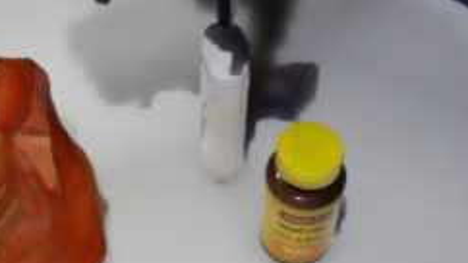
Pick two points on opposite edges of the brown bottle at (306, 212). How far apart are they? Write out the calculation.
Real size ≈ 4.7 cm
Endpoints: (263, 205), (336, 218)
Apparent size = √((336 − 263)² + (218 − 205)²) = 74 px
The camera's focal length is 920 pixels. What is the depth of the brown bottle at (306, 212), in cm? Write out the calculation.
Distance = focal length × real size / apparent size = 920 × 4.7 / 74 = 58.4 cm
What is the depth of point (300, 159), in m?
0.536
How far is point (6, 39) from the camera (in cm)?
70.4
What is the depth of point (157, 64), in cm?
70.6
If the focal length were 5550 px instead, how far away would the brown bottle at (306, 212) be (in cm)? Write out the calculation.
Distance = focal length × real size / apparent size = 5550 × 4.7 / 74 = 352.5 cm
